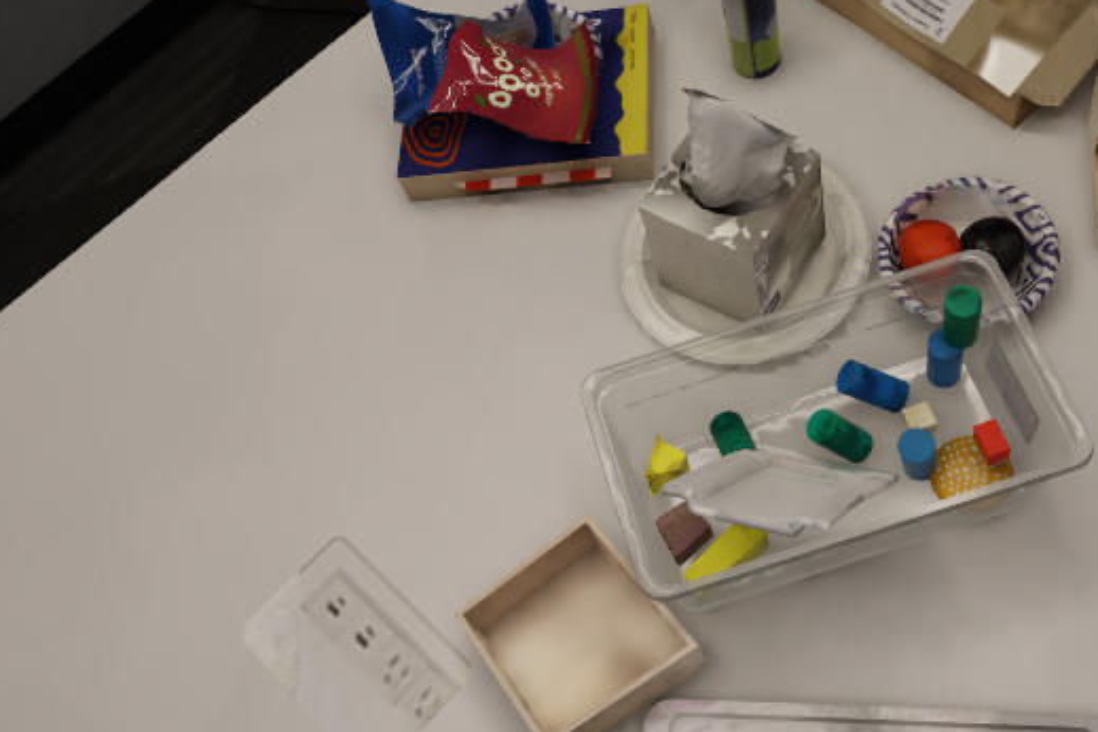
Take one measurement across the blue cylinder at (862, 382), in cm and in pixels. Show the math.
True span: about 6.1 cm
Opposite edges: (837, 373), (907, 400)
Span in pixels = sqrt((907 - 837)^2 + (400 - 373)^2) = 75 px
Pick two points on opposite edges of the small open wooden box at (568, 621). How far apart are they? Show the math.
True span: about 14.2 cm
Opposite edges: (526, 559), (633, 714)
Span in pixels = sqrt((633 - 526)^2 + (714 - 559)^2) = 188 px
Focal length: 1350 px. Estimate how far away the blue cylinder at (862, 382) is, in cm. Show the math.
Distance from the camera = focal length * true span / span in pixels = 1350 * 6.1 / 75 = 109.8 cm
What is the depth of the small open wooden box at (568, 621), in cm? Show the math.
Distance from the camera = focal length * true span / span in pixels = 1350 * 14.2 / 188 = 102.0 cm
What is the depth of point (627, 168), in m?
1.268
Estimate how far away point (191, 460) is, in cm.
122.0
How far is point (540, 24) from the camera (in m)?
1.285
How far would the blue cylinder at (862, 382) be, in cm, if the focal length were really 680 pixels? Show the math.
Distance from the camera = focal length * true span / span in pixels = 680 * 6.1 / 75 = 55.3 cm
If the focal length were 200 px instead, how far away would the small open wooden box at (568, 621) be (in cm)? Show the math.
Distance from the camera = focal length * true span / span in pixels = 200 * 14.2 / 188 = 15.1 cm
